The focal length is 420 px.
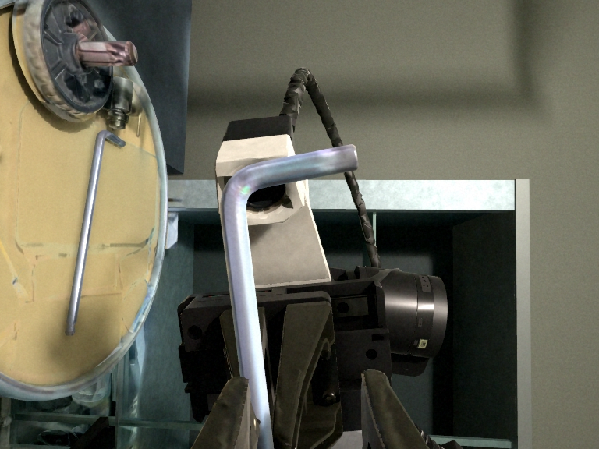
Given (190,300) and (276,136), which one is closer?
(276,136)

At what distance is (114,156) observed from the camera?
526 millimetres

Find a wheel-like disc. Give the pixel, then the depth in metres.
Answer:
(83, 58), 0.397 metres

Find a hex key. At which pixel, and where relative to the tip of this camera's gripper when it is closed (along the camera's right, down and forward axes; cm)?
(299,170), offset (-0.2, -5.3, 0.9)

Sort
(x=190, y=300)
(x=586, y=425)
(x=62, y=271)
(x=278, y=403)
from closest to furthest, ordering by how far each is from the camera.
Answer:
1. (x=278, y=403)
2. (x=190, y=300)
3. (x=62, y=271)
4. (x=586, y=425)

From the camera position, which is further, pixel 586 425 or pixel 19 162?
pixel 586 425

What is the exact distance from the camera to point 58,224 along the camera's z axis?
1.389 feet

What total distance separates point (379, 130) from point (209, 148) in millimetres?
566

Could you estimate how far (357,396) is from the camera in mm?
194

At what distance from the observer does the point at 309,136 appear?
139.2 centimetres

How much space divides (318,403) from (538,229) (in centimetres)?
132.4

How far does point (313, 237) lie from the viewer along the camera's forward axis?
19.7 centimetres

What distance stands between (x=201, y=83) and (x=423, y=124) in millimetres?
755

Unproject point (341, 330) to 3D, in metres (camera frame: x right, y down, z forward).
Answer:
(0.021, 0.053, 0.212)

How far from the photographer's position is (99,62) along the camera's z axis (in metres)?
0.398

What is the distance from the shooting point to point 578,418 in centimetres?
122.6

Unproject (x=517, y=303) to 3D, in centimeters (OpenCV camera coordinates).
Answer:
(40.2, 14.6, 77.2)

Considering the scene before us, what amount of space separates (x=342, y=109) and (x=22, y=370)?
1.197 m

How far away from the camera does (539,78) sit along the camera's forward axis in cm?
133.9
